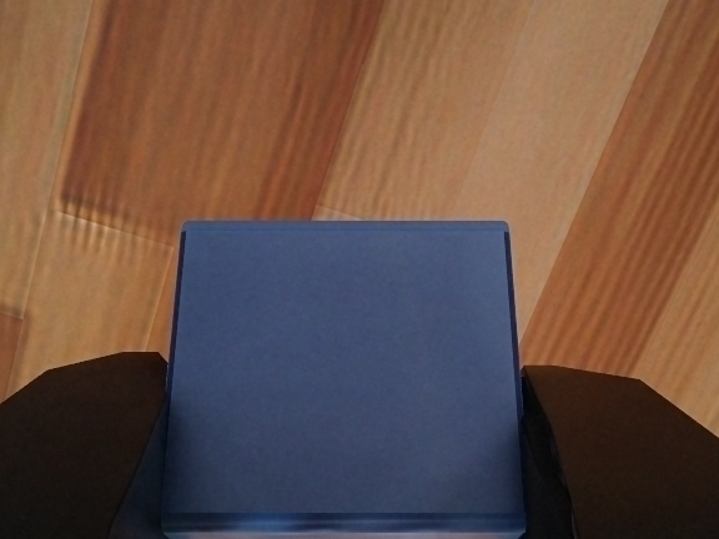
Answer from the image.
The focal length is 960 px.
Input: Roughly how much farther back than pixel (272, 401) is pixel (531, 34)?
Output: 13.7 cm
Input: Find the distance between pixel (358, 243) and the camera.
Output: 8.5 cm
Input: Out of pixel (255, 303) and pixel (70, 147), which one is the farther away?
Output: pixel (70, 147)
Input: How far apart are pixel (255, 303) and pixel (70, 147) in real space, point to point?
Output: 15.9 cm
